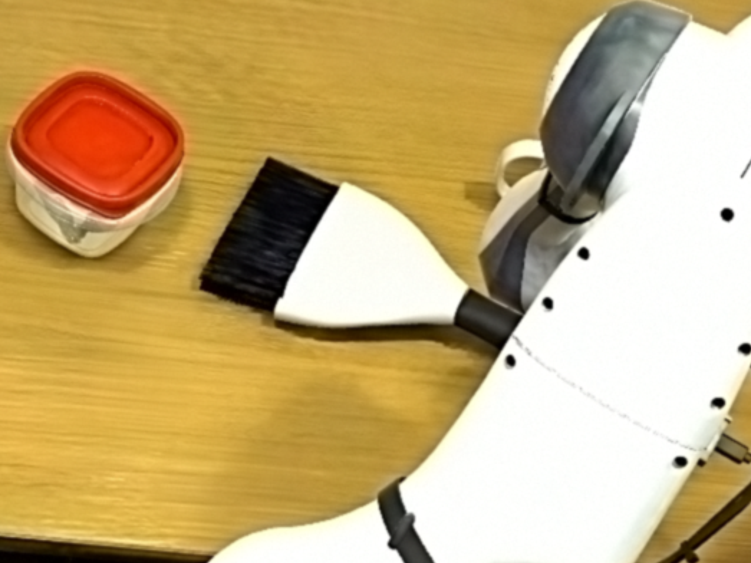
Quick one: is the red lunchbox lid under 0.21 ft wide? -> No
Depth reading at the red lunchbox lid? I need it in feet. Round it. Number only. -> 7
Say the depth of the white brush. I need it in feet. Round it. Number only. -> 7
